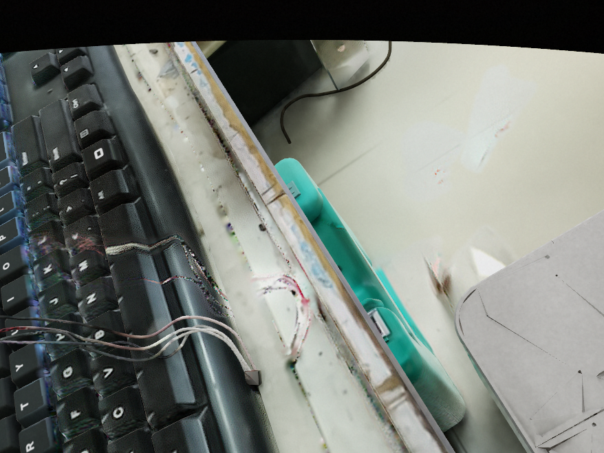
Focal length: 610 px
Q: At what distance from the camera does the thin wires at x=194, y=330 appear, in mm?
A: That's 249 millimetres.
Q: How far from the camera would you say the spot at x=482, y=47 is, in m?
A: 1.185 metres or so.
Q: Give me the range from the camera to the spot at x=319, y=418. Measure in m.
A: Estimated at 0.233 metres.
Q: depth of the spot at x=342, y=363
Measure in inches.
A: That's 9.4 inches.
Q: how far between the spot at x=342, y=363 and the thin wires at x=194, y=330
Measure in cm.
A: I get 6.2 centimetres.
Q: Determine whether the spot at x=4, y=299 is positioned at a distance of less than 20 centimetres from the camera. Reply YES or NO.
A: NO.
